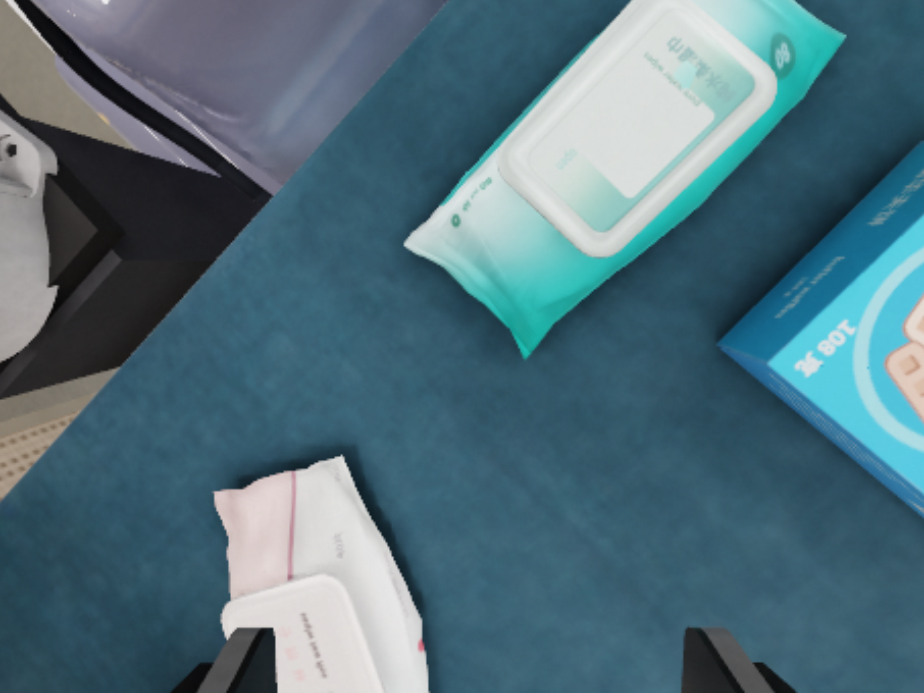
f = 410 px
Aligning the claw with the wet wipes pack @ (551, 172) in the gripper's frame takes 36mm right and 120mm up.
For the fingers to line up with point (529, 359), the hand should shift 37mm right.
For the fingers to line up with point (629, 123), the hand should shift 67mm right.
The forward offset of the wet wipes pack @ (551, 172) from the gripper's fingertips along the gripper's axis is 96mm.
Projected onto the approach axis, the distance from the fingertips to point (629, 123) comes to 93mm.
